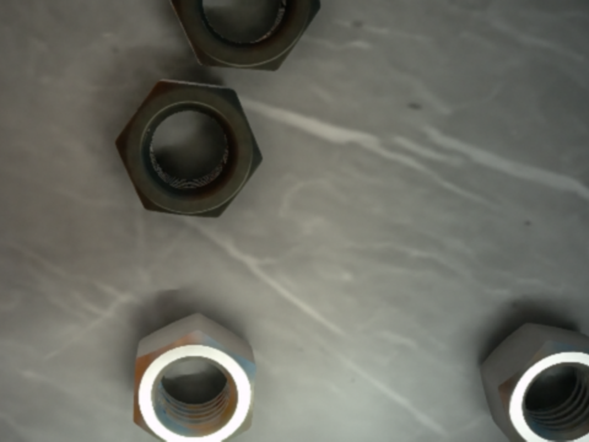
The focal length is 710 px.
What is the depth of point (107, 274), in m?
0.15
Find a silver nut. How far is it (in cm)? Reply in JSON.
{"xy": [189, 339], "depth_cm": 13.7}
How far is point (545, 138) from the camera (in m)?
0.14
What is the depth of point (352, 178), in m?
0.14
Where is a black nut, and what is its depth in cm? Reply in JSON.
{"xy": [198, 197], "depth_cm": 12.9}
